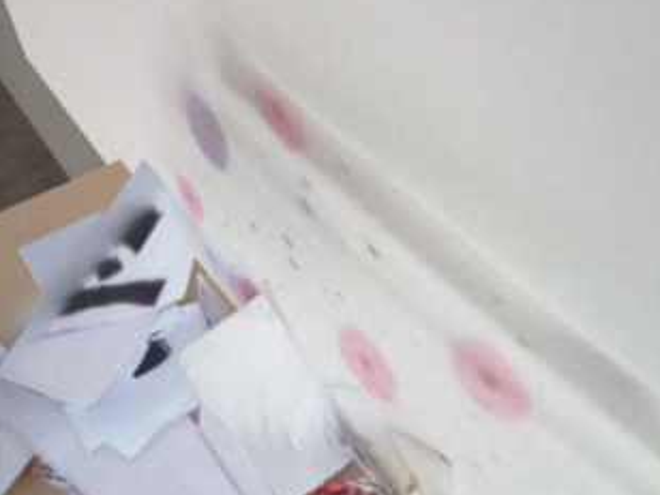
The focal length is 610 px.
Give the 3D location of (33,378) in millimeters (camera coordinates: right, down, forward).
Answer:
(-374, 164, 725)

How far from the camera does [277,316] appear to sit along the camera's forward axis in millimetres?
790

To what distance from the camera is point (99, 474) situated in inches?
29.08

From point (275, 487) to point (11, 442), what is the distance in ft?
1.202

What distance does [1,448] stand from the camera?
763 mm

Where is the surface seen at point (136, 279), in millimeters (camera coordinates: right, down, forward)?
(-271, 45, 827)

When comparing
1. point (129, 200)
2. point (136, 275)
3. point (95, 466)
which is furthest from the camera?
point (129, 200)

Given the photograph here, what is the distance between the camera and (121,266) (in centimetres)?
83.9

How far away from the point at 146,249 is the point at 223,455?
315 mm

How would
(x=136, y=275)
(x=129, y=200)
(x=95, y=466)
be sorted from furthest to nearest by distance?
(x=129, y=200) > (x=136, y=275) > (x=95, y=466)

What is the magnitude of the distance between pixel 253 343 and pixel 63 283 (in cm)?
28.7

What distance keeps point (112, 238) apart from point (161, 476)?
34.7 cm

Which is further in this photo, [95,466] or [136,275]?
[136,275]

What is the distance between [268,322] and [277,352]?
0.133 ft

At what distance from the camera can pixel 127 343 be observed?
76.7 centimetres

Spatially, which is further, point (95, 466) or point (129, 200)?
point (129, 200)

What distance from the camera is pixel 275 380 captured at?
765 mm

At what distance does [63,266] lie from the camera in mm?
842

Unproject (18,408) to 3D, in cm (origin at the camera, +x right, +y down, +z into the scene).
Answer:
(-42.7, 22.0, 78.2)

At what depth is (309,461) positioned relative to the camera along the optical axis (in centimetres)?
76.1

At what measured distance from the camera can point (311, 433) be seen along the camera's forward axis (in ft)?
2.526

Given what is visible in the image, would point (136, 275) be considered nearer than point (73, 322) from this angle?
No

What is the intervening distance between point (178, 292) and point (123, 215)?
17.0 centimetres
